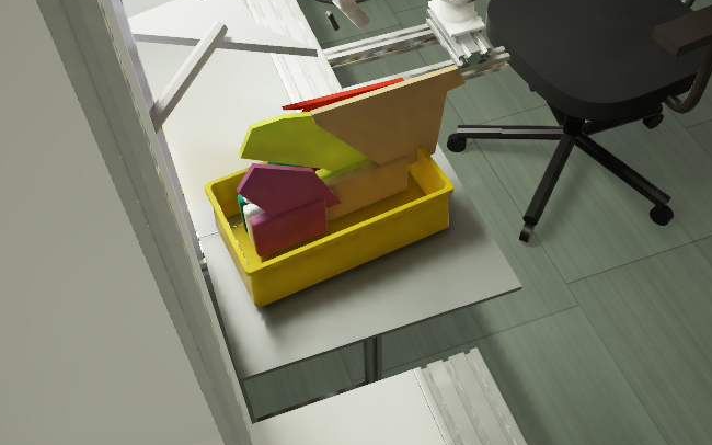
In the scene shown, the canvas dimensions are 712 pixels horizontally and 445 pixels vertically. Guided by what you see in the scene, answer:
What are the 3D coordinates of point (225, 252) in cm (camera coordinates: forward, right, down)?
(108.0, -18.6, 4.3)

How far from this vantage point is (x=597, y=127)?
83.05 inches

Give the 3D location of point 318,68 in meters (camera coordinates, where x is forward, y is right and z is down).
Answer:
(1.321, -0.066, -0.268)

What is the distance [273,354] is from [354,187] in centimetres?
25.9

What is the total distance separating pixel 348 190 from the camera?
3.505ft

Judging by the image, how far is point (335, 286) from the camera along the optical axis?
1040 millimetres

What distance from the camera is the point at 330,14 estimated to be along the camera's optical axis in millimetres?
1199

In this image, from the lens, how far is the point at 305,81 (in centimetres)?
130.1

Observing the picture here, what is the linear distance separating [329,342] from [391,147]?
279 millimetres

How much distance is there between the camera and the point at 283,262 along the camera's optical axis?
965mm

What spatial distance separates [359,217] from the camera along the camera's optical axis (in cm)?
110.7

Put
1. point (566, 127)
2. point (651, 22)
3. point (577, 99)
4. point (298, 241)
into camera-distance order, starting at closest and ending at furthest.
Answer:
point (298, 241) → point (577, 99) → point (651, 22) → point (566, 127)

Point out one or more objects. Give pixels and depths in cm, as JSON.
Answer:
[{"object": "yellow bin", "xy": [336, 247], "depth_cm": 100.4}, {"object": "beige board", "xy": [415, 121], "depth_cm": 103.2}]

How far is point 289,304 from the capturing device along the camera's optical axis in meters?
1.024

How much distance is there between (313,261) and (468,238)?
232 millimetres

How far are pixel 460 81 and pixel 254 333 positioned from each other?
432mm

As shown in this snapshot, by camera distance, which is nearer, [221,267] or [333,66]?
[221,267]

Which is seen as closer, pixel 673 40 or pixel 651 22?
pixel 673 40
